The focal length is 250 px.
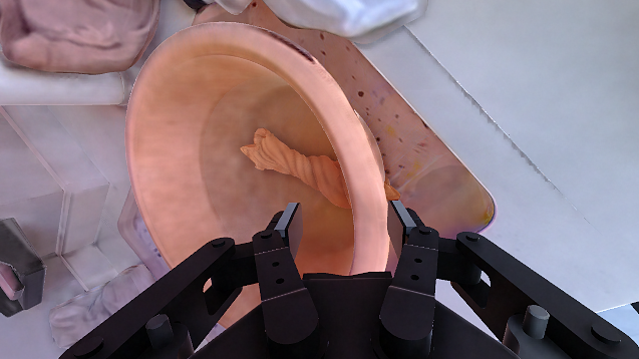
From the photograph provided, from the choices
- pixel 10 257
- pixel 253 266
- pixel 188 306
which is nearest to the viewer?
pixel 188 306

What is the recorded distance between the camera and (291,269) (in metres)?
0.080

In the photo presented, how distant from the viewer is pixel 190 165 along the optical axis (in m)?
0.364

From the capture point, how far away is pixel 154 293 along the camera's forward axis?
0.082m

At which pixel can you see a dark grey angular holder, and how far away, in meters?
(22,258), 0.343 meters

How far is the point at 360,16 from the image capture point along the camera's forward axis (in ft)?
0.529

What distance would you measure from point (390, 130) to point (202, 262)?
0.857 ft

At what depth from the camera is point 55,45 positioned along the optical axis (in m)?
0.248

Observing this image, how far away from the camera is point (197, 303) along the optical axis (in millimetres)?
89

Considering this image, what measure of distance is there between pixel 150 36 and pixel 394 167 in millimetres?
285

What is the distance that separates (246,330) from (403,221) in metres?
0.083

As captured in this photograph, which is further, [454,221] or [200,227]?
[200,227]

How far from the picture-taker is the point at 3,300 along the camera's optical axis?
1.302 feet

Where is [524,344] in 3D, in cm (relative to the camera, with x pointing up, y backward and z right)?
(-4.4, -6.0, 5.5)

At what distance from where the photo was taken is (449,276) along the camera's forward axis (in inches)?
3.93

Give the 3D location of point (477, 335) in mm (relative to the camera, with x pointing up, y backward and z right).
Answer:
(-39, -57, 40)

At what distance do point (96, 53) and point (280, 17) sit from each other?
7.40 inches

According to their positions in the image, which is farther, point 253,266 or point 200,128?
point 200,128
